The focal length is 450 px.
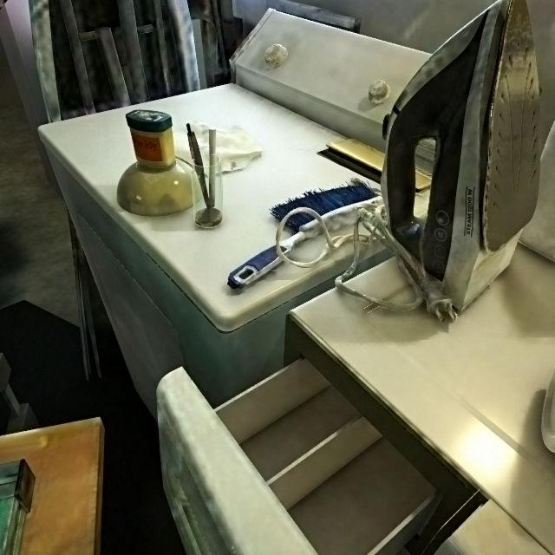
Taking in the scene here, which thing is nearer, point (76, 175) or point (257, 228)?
point (257, 228)

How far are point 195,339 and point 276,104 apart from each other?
2.153 feet

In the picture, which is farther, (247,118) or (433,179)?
(247,118)

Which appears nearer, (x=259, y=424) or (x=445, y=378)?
(x=445, y=378)

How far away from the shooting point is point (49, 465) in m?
0.502

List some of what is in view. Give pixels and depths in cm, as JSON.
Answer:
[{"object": "shiny gold slab", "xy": [349, 148], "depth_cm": 87.6}, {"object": "clear glass jar", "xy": [207, 211], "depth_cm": 65.6}, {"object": "iron", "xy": [490, 166], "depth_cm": 36.0}, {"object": "petroleum jelly jar", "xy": [153, 146], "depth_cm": 67.4}]

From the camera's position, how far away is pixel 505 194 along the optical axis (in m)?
0.392

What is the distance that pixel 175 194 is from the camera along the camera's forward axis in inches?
27.34

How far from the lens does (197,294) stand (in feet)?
1.885

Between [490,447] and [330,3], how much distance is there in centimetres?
138.9

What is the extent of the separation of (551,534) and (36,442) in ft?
1.682

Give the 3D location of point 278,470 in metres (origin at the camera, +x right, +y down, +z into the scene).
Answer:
(0.001, 0.189, 0.442)

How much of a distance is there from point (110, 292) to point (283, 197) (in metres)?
0.559

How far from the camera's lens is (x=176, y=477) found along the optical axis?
0.377 m

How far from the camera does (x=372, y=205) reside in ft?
1.879

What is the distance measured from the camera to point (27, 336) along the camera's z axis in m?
1.750

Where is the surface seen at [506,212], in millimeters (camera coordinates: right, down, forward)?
(204, -58, 402)

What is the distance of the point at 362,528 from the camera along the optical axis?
403 millimetres
